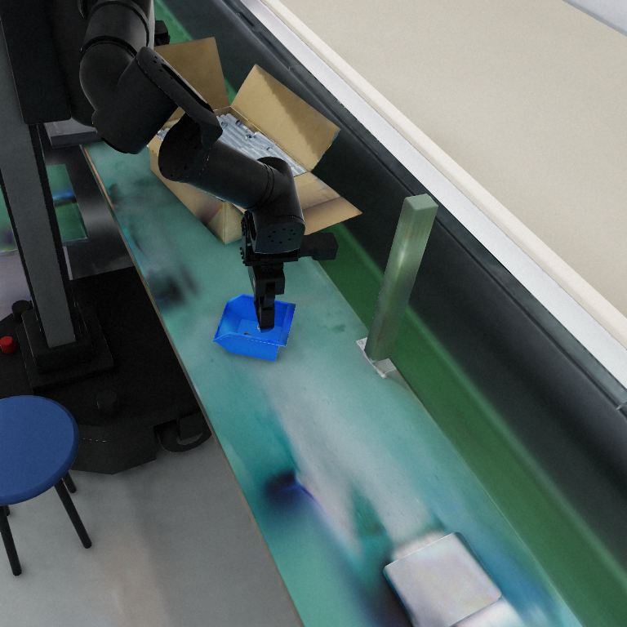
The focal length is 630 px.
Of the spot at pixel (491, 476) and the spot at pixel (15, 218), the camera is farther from the spot at pixel (15, 218).
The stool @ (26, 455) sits 139.3 cm from the camera.
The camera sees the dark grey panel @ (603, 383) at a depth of 132.1 cm.
